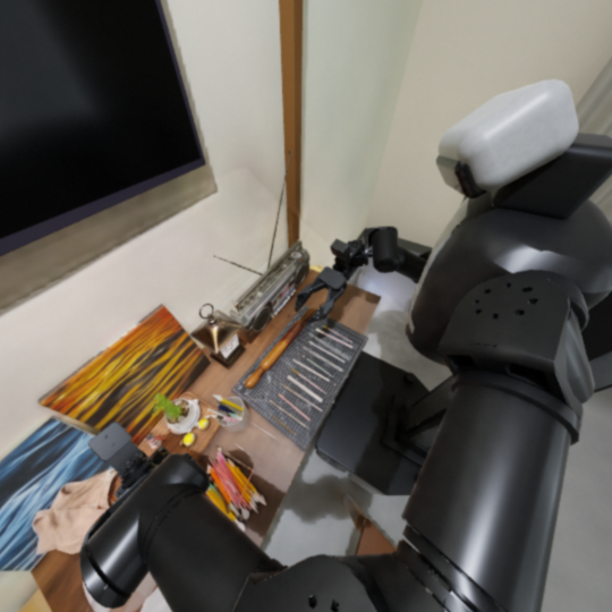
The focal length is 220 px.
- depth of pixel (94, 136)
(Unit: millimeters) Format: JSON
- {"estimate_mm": 330}
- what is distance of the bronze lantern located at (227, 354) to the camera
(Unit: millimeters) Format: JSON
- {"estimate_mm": 779}
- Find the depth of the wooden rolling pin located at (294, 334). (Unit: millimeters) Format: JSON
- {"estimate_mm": 861}
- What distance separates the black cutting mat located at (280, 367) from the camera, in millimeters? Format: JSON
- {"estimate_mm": 815}
